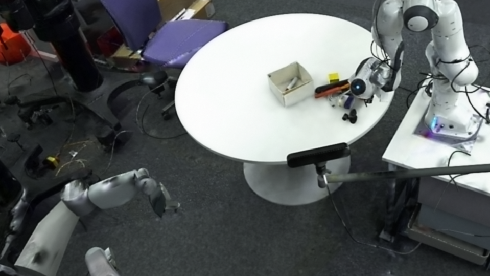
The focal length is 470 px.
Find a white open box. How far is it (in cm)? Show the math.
Location: (286, 73)
Edges: (272, 92), (310, 75)
Apparent size = sqrt((310 - 272)^2 + (92 - 75)^2) = 42 px
Physical size: about 21.8 cm
Distance from the camera = focal length * physical size / apparent size = 470 * 21.8 / 42 = 244.0 cm
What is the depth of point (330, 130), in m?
2.26
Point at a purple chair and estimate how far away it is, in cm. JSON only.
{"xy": [140, 5], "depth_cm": 320.5}
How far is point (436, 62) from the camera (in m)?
1.90
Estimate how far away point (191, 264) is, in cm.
270.1
